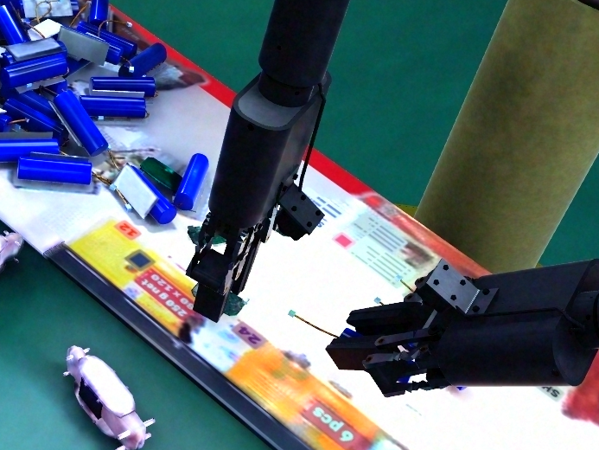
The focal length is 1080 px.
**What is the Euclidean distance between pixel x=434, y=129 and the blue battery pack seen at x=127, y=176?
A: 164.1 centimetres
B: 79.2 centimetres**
A

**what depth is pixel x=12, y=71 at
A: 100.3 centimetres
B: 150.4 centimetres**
A

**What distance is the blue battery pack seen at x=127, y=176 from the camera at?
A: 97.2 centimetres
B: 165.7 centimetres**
A

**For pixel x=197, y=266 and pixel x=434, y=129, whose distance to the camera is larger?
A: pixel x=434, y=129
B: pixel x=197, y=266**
A

